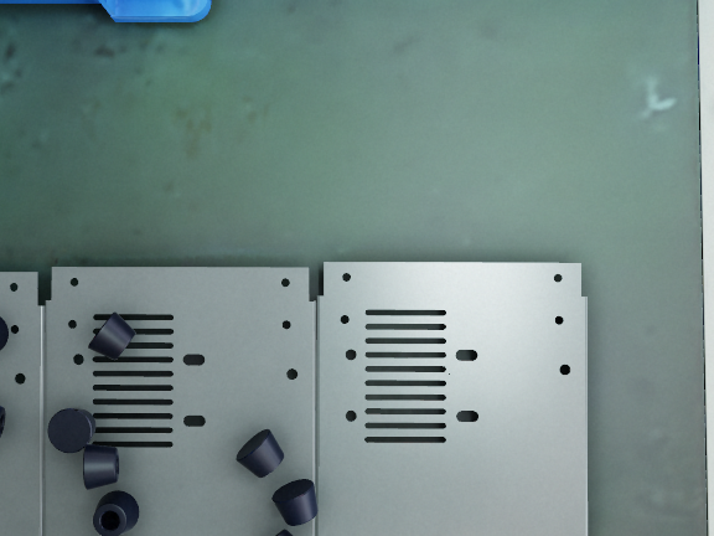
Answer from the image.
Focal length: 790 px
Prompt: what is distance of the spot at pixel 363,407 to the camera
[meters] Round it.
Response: 0.34 meters

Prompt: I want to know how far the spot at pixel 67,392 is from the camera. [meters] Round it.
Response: 0.33 meters

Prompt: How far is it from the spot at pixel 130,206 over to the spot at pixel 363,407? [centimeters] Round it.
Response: 13 centimeters

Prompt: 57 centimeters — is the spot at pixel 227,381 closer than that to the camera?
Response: yes

